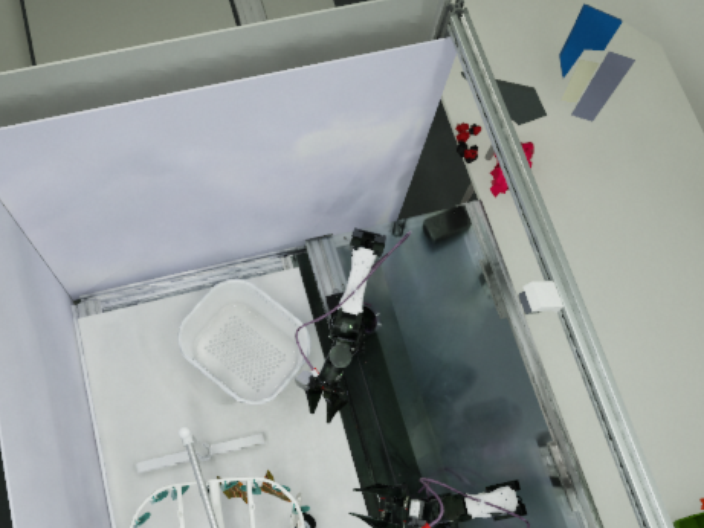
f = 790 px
- range to the white laundry basket at x=243, y=348 (m): 2.38
- depth reading for the hanger stand at x=191, y=455 (m): 1.71
- foreground pick, point x=553, y=296 vs point x=258, y=516: point x=553, y=296
- depth reading for point x=274, y=325 (m): 2.40
- measured depth of point x=208, y=338 (m): 2.38
- measured depth of point x=315, y=324 (m): 2.44
- point x=358, y=496 observed depth (m): 2.26
